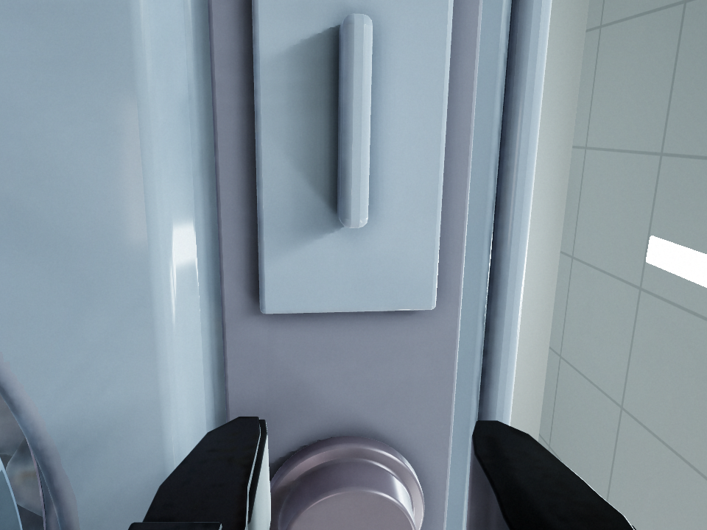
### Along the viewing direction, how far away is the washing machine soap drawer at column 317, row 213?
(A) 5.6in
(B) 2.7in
A

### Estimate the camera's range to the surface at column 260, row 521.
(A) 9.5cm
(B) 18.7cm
A

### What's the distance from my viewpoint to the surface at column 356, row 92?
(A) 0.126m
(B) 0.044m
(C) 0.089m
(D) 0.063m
A

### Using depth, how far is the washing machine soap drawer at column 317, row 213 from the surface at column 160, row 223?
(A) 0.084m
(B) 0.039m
B

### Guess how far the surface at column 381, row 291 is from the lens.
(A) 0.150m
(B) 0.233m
A

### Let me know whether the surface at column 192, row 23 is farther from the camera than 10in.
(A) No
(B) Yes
A

